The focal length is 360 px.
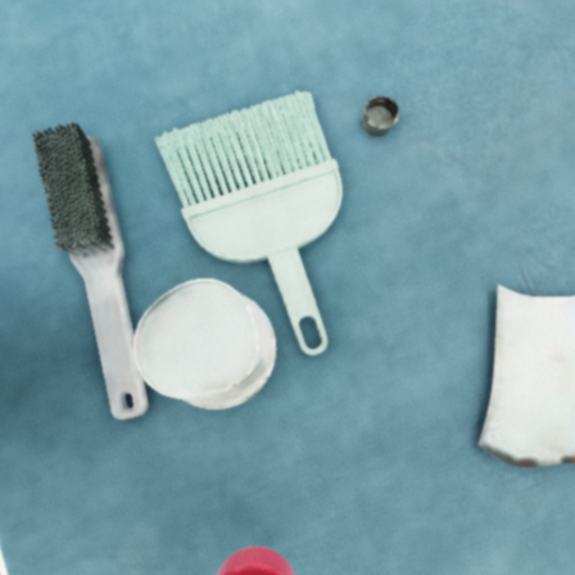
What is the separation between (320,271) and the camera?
0.269 metres

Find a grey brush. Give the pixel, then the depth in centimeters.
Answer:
(95, 253), 25.4 centimeters

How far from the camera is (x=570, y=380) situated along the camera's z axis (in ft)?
0.768

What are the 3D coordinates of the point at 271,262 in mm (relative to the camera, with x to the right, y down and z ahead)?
(-12, -16, 259)

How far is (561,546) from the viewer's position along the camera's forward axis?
239 mm

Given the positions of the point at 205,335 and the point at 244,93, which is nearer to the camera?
the point at 205,335

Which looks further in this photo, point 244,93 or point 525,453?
point 244,93

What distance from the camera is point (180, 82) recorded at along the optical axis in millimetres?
292

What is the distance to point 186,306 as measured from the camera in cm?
16.9

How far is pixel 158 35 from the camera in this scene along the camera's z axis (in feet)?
0.980

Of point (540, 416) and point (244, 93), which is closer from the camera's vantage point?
point (540, 416)

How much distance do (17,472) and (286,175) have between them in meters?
0.286

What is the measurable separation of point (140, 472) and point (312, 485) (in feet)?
0.400

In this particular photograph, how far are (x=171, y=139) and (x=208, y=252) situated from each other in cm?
8.8

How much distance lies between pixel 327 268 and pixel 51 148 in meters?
0.206

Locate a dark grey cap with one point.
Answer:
(377, 112)

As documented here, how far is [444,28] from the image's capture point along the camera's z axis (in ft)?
1.011

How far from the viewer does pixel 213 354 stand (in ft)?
0.543

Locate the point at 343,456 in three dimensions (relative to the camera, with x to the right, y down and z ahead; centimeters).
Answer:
(3.9, 12.1, 24.5)
